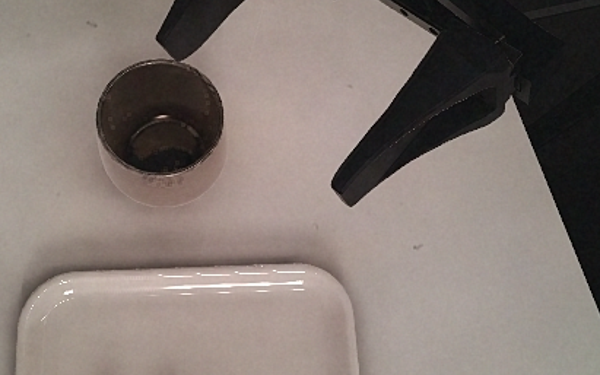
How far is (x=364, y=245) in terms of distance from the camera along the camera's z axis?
0.419m

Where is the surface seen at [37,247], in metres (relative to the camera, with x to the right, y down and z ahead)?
(-0.159, 0.036, 0.389)

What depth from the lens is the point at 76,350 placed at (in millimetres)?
375

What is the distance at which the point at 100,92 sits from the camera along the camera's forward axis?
1.381 ft

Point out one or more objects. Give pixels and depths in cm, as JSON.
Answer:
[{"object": "silver cup", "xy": [172, 107], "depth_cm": 40.7}]

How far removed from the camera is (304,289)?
40.3 cm

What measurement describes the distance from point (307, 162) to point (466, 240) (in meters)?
0.111

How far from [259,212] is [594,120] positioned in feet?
2.624

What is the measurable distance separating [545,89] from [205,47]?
1051 millimetres

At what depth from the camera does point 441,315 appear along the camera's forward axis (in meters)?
0.415

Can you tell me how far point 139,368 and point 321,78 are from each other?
0.219m

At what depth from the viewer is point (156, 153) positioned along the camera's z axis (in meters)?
0.406

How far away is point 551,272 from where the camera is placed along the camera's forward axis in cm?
43.3

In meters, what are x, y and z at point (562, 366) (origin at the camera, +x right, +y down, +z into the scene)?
(0.157, 0.108, 0.417)

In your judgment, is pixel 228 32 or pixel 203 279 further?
pixel 228 32

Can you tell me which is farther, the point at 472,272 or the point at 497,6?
the point at 472,272

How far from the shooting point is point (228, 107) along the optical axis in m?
0.431
